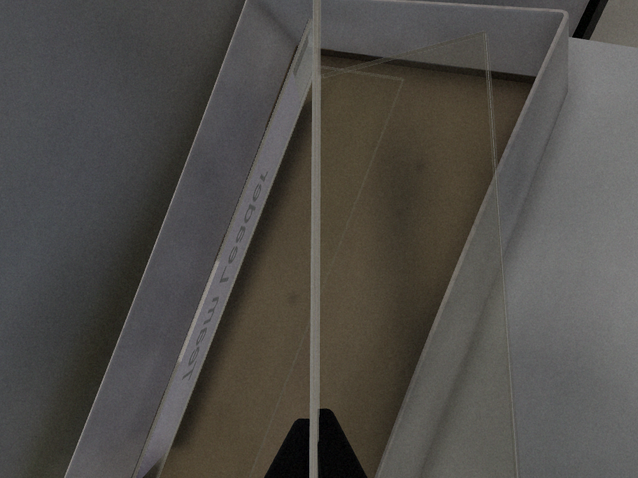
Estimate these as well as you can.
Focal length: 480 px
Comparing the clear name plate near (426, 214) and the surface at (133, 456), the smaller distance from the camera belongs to the clear name plate near (426, 214).
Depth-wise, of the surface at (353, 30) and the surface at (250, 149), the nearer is the surface at (353, 30).
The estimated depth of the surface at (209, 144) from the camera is 0.238m.
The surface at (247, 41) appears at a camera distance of 0.240m.
